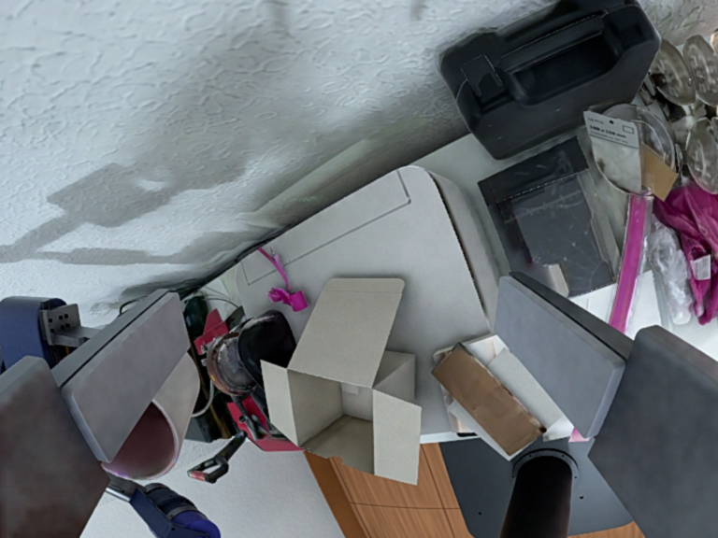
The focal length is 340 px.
the black tool case near column 526, row 97 depth - 263 mm
the smoky goblet near column 700, row 141 camera distance - 225 mm
est. distance the open cardboard box near column 322, row 418 to the black tool case near column 526, row 97 - 440 mm
the dark grey flat slab near column 546, row 241 to the point at column 261, row 431 dist - 651 mm
larger camera distance the open cardboard box near column 322, row 418 or the flat brown rectangle near column 452, row 369 - The open cardboard box
camera-to-dark grey flat slab near column 546, row 241 distance - 392 mm
